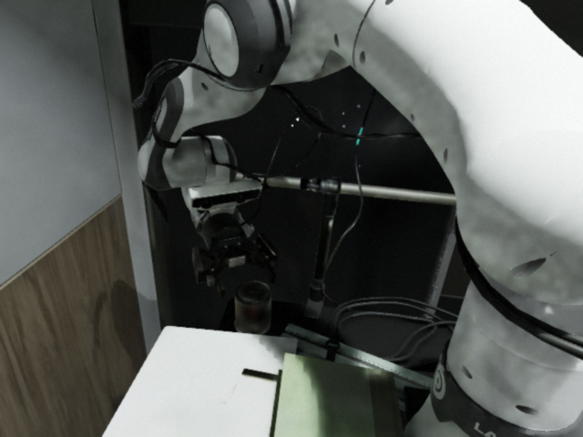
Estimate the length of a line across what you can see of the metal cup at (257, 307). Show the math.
Real size ≈ 5.8 cm
Endpoints: (235, 307), (271, 307)
Apparent size = 271 − 235 = 36 px
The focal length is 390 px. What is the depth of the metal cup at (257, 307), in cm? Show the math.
Depth = focal length × real size ÷ apparent size = 390 × 5.8 ÷ 36 = 62.8 cm
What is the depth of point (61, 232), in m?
0.919
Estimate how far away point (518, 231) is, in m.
0.190
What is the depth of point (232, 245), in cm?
71.1
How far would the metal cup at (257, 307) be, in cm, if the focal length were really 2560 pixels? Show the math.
Depth = focal length × real size ÷ apparent size = 2560 × 5.8 ÷ 36 = 412.4 cm
